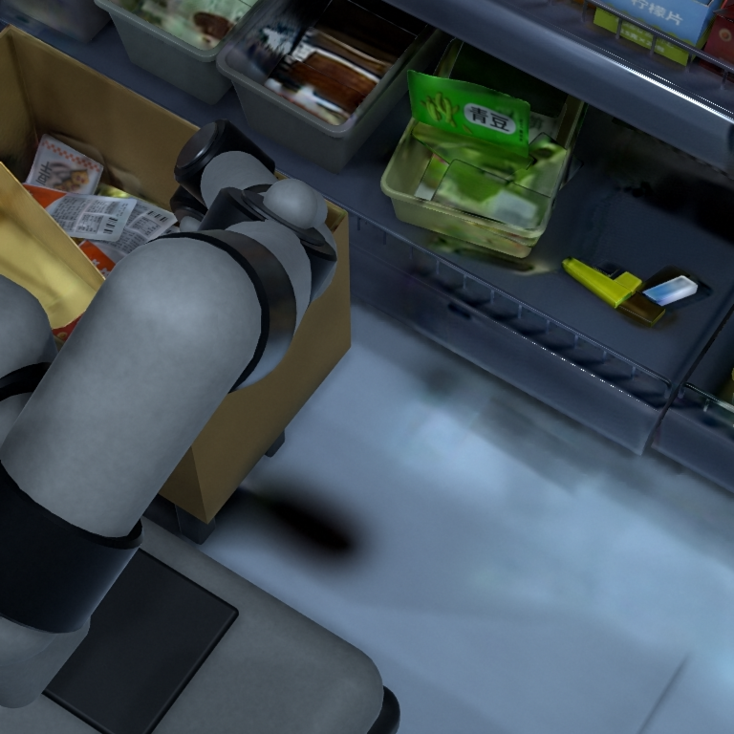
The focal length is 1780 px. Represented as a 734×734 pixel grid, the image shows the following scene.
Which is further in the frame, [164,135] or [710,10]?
[164,135]

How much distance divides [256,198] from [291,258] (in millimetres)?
129

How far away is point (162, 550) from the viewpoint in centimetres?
154.8

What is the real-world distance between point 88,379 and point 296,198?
29.8cm

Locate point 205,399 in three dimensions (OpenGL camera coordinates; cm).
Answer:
(-8.0, -1.6, -88.5)

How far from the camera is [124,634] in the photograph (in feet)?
4.914

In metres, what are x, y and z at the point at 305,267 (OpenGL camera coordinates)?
(-0.037, 0.060, -1.072)

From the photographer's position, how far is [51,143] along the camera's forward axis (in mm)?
1717

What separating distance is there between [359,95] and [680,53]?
1.598 ft

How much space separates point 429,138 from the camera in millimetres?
1752

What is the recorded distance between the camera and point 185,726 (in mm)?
1464

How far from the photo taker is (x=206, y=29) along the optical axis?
1.820 metres

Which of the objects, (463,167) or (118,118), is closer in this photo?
(118,118)

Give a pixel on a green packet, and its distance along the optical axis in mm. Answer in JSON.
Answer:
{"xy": [506, 127], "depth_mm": 1712}

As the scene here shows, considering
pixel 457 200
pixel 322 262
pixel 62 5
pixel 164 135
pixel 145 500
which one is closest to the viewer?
pixel 145 500

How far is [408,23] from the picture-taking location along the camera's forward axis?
1.849 metres

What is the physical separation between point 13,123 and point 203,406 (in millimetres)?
876

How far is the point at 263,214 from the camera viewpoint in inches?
44.23
